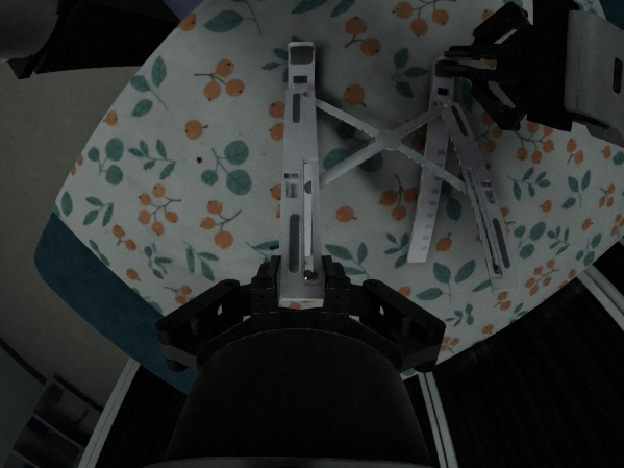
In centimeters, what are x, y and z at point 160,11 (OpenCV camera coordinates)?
(-32.4, -48.4, 49.0)

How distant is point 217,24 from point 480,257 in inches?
19.09

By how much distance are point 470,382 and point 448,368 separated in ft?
0.327

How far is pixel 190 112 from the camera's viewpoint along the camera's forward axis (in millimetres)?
336

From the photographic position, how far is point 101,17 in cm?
31.3

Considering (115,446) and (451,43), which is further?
(115,446)

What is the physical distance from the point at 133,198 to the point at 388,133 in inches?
13.78

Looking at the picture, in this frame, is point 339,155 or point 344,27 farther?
point 339,155

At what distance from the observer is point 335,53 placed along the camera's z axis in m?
0.304

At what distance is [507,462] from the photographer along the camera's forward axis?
483mm

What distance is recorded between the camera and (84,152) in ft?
1.162

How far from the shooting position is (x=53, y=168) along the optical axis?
42.88 inches

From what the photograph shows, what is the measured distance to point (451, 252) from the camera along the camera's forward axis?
0.426m

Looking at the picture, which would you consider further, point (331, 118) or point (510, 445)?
point (510, 445)

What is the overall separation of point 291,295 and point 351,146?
0.726 feet

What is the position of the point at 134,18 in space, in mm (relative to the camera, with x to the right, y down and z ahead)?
(-313, -387, 390)

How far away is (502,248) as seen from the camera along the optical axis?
223 millimetres
